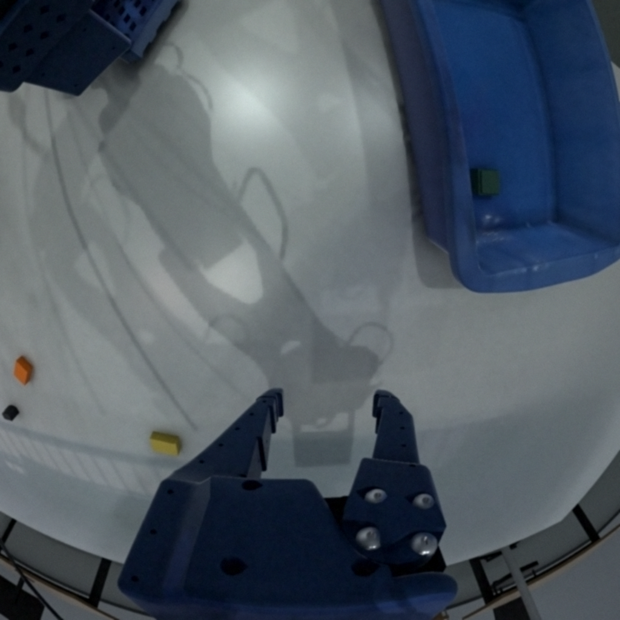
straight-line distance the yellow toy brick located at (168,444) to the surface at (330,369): 14.9 centimeters
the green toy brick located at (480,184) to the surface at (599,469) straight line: 65.0 centimeters
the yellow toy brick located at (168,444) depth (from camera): 21.8 centimeters
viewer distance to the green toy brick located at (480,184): 14.9 centimeters
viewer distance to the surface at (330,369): 20.6 centimeters
